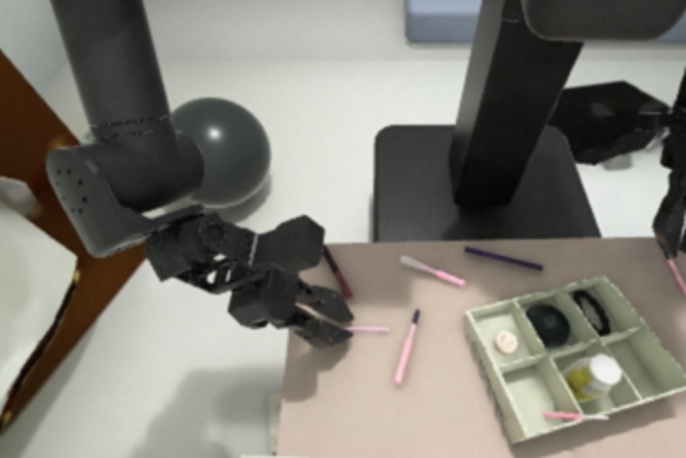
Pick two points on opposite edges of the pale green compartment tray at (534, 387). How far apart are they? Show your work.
Real size ≈ 23.1 cm
Edge pixels: (485, 378), (649, 328)
Size in the image = √((649 − 485)² + (378 − 328)²) = 171 px
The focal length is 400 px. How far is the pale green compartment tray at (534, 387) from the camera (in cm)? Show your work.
Distance from the camera = focal length × real size ÷ size in the image = 400 × 23.1 ÷ 171 = 54.0 cm
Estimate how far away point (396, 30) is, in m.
2.104
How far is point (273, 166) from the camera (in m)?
1.585
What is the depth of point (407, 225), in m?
1.030
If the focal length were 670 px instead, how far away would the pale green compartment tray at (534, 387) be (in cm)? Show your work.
Distance from the camera = focal length × real size ÷ size in the image = 670 × 23.1 ÷ 171 = 90.5 cm
